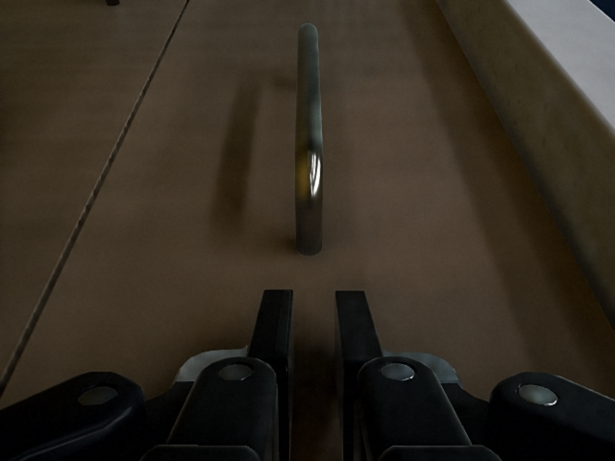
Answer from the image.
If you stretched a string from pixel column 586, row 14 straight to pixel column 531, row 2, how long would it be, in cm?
2.3 cm
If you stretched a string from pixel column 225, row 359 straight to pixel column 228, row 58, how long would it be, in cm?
20.2 cm
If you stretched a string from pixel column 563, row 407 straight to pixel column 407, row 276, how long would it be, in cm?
7.9 cm
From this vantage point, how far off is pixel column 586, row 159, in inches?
5.8 in
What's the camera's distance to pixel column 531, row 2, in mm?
208 mm
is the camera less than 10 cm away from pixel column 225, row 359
yep
